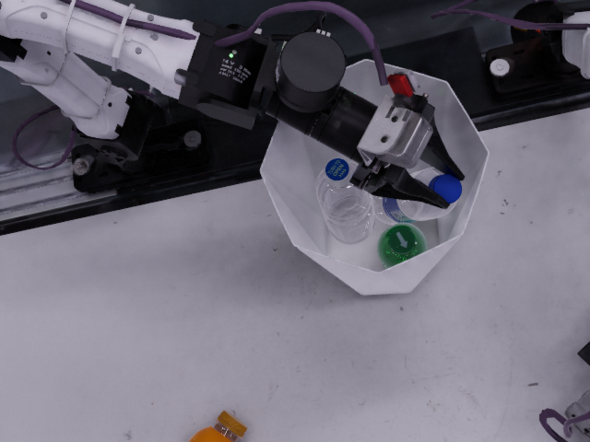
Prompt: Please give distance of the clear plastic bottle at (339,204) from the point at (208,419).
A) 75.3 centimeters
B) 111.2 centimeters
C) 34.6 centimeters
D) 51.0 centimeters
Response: C)

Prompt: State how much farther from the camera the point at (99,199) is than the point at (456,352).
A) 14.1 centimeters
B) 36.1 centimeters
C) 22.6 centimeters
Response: A)

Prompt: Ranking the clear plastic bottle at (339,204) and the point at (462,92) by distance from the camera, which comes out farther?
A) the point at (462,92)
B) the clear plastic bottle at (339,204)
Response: A)

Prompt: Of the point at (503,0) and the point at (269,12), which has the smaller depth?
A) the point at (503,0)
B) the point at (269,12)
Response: B)

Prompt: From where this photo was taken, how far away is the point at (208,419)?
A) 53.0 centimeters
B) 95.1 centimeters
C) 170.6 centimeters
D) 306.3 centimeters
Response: B)

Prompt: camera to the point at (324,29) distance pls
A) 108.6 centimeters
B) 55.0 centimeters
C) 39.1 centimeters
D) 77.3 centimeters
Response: A)

